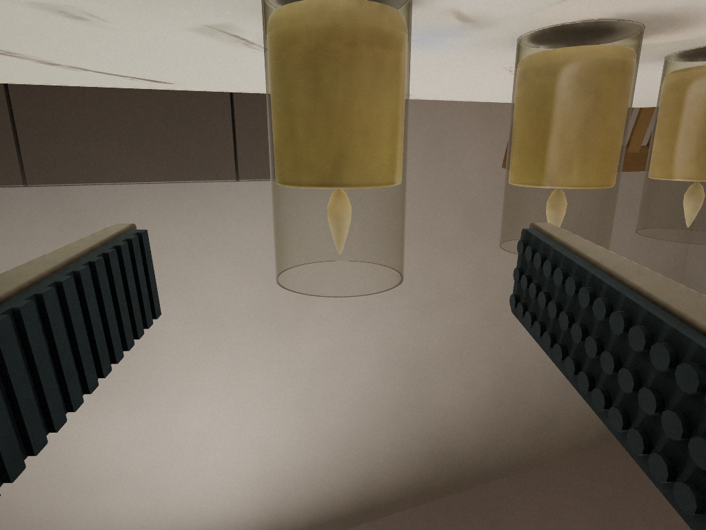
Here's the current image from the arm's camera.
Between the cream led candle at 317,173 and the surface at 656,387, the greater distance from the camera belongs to the cream led candle at 317,173.
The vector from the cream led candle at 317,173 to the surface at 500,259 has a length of 1.9 meters.
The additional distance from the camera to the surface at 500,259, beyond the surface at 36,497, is 0.5 meters.
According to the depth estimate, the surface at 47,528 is 1.4 meters from the camera.
